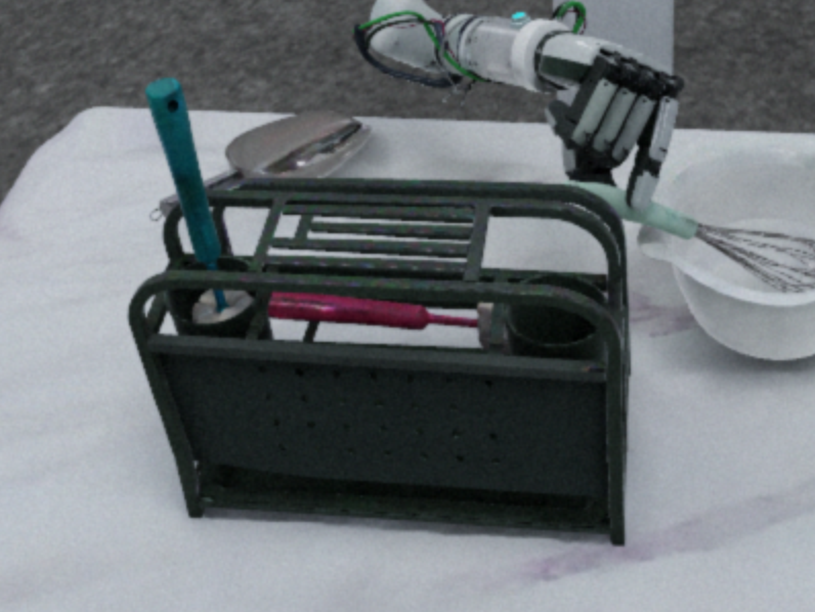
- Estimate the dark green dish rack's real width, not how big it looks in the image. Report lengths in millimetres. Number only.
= 348
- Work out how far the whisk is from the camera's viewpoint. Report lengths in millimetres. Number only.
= 1014
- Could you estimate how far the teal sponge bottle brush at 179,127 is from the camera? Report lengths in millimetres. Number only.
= 835
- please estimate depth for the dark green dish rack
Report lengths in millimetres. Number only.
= 890
